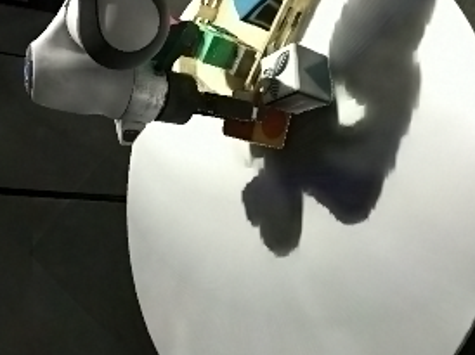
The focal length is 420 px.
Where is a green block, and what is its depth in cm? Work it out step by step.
Pixel: (217, 45)
Edges: (199, 43), (234, 55)
Apparent size = sqrt((234 - 199)**2 + (55 - 43)**2) = 37 px
Physical size ~ 6.5 cm
Distance = focal length * physical size / apparent size = 420 * 6.5 / 37 = 73.8 cm
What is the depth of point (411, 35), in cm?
48.4
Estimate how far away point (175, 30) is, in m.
0.533
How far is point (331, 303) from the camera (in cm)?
57.3
